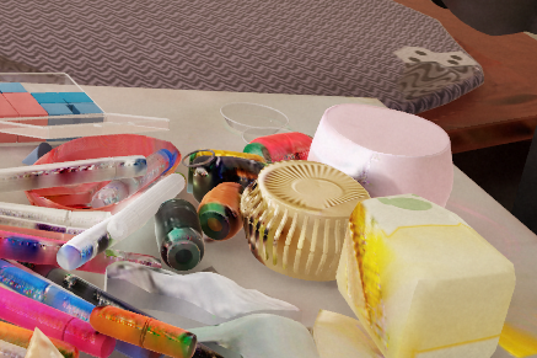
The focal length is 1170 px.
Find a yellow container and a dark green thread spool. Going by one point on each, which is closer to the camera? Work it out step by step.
Yellow container: at (413, 262), depth ≈ 58.0 cm
Dark green thread spool: at (186, 242), depth ≈ 64.4 cm
Comparison: 58.0 < 64.4
Answer: yellow container
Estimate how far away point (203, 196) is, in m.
0.733
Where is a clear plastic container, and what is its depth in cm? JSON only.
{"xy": [94, 126], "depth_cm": 70.2}
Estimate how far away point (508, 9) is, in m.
0.646
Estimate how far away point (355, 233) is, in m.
0.634
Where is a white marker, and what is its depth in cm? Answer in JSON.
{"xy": [4, 182], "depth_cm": 67.6}
